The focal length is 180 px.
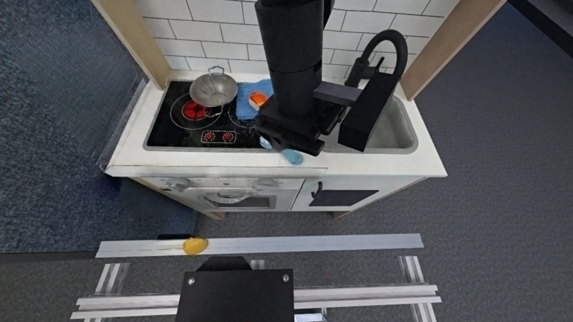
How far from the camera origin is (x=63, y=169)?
14.60 inches

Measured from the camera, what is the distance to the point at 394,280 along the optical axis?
86.2 cm

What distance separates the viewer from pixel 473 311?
0.831 meters

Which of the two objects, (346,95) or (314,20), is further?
(346,95)

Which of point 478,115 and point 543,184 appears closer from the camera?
point 543,184

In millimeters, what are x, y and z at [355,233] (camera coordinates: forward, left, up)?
(947, -372, -391)

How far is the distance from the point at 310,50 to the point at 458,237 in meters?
1.348

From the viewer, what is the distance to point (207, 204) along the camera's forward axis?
0.575 m

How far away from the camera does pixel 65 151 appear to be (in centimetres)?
37.5

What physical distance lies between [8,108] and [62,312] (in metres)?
0.951

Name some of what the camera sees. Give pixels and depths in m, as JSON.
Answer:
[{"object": "metal pan", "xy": [215, 89], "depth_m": 0.407}, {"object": "oven door", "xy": [276, 196], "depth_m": 0.502}, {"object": "tap spout", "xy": [403, 50], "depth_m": 0.304}, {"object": "blue brush", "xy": [290, 154], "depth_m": 0.348}, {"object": "gray stove knob", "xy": [177, 183], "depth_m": 0.356}]

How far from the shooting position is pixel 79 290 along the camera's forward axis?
0.761 metres

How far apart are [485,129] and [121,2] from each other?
2.087 metres

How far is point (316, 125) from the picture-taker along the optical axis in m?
0.199

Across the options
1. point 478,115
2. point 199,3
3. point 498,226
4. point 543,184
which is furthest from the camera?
point 478,115

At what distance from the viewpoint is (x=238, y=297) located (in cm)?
22.0

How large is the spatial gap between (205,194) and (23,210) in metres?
0.296

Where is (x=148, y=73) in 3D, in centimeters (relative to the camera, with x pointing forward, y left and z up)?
(36.6, 28.8, 18.3)
